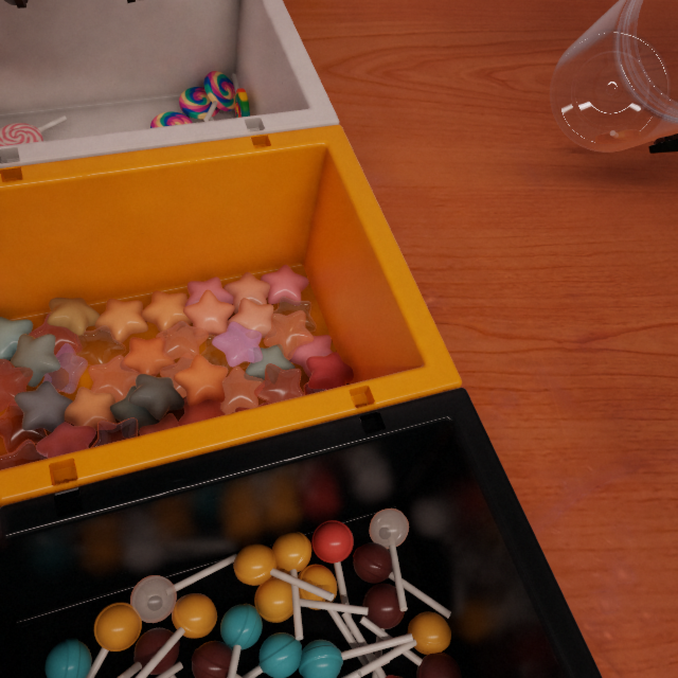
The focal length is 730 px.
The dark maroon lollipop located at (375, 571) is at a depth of 259 mm.
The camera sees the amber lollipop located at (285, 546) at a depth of 259 mm.
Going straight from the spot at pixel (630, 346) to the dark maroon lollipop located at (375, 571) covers 178 mm.
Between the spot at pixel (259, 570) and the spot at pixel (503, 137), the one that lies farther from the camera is the spot at pixel (503, 137).
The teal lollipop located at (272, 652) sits 240 mm from the camera.
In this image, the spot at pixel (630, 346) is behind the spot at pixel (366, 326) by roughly 74 mm.
